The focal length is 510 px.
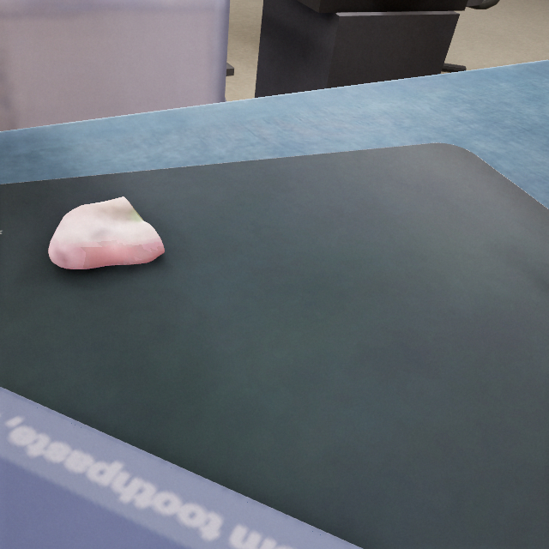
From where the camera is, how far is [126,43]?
38.8 cm

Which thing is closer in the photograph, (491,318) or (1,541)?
(1,541)

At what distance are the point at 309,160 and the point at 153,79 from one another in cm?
24.8

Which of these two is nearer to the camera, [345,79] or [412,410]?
[412,410]

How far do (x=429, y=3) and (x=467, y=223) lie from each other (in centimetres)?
37.0

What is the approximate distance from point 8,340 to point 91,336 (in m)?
0.02

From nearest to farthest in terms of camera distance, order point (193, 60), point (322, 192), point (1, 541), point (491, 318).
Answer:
1. point (1, 541)
2. point (491, 318)
3. point (322, 192)
4. point (193, 60)

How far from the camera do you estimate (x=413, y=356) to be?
0.14m

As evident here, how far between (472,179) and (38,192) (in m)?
0.18

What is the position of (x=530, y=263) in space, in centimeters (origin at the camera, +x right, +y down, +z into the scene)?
(9.3, -0.4, 18.6)

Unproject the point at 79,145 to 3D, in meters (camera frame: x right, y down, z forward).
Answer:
(-0.083, -0.055, 0.217)

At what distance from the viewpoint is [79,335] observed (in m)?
0.14

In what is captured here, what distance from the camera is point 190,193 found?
19.5 centimetres

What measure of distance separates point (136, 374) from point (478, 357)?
0.10 meters

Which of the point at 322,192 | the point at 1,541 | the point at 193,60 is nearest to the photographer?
the point at 1,541

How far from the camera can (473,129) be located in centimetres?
27.9

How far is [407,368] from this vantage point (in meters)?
0.14

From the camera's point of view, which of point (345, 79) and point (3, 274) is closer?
point (3, 274)

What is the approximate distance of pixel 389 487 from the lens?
0.377 feet

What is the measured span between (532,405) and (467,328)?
2.9 cm

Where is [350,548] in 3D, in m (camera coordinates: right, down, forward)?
(0.010, 0.036, 0.066)

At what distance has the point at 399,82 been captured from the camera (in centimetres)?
32.2

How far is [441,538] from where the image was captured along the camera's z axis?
4.24 inches
